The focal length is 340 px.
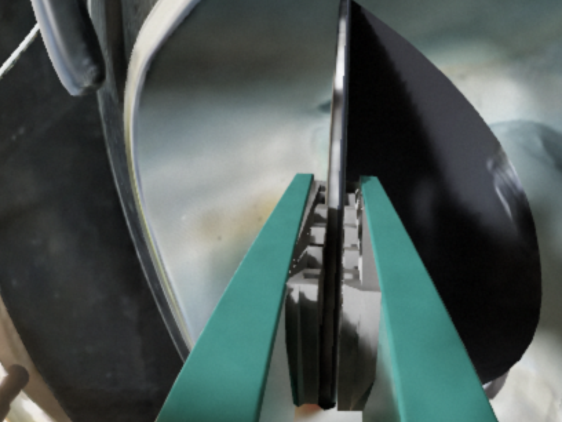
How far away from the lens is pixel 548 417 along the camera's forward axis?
18.1cm

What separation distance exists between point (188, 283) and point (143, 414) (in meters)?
0.183

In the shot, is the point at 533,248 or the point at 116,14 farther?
the point at 116,14

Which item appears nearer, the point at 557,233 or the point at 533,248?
the point at 533,248

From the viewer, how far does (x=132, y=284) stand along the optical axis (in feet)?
1.047

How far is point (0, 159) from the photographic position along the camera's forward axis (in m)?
0.237

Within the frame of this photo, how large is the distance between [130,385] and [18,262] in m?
0.169

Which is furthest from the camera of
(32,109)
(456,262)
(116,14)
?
(32,109)

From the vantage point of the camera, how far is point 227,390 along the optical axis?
0.078 ft

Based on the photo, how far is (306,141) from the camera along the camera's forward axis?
32.6cm

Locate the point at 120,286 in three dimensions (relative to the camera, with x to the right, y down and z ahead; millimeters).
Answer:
(-164, 71, 311)

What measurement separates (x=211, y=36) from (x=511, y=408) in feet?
1.312

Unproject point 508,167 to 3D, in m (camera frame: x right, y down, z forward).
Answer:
(0.086, -0.018, 0.107)

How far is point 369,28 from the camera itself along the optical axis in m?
0.094

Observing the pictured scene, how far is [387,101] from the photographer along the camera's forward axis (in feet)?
0.398

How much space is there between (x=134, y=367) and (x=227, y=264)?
0.529 ft

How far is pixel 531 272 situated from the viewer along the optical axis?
101 mm

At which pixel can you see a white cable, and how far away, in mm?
[3,69], 174 mm

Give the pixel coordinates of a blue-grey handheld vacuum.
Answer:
(83,73)
